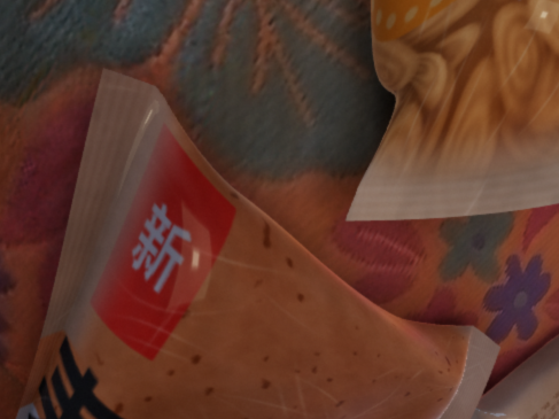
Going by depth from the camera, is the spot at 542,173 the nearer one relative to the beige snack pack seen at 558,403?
yes
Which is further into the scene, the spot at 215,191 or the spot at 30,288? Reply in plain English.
The spot at 30,288 is further away.
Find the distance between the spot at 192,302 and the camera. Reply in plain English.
I'd estimate 62 millimeters.
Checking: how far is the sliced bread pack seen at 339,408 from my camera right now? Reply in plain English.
Roughly 80 millimeters from the viewpoint.
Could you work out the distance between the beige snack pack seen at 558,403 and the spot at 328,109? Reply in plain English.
roughly 132 millimeters
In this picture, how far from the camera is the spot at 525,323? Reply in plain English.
140 millimeters or so.
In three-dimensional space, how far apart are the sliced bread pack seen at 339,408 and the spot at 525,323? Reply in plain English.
The distance is about 98 millimeters.
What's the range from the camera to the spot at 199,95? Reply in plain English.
86 millimeters or so.
